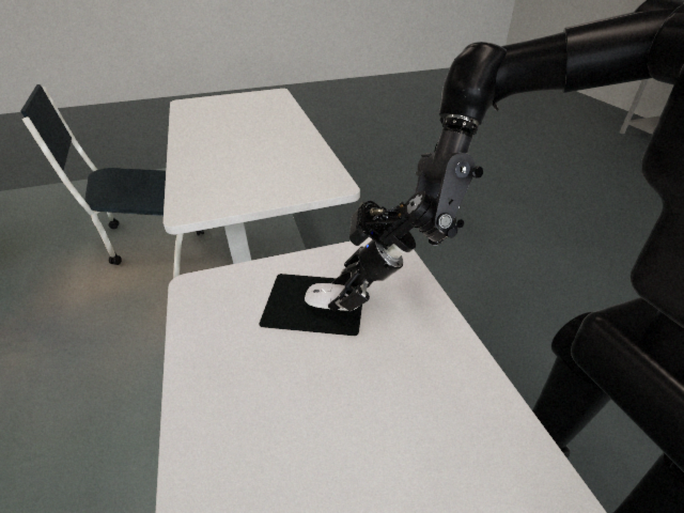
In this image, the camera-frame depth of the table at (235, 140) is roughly 159.1 centimetres.
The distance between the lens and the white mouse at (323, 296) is 80.6 centimetres.
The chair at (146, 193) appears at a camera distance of 186.6 centimetres.
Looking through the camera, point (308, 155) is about 146.9 centimetres away.
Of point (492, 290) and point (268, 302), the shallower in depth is point (268, 302).
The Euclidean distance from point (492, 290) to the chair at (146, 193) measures 173.0 centimetres.
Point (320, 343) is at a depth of 78.2 centimetres.
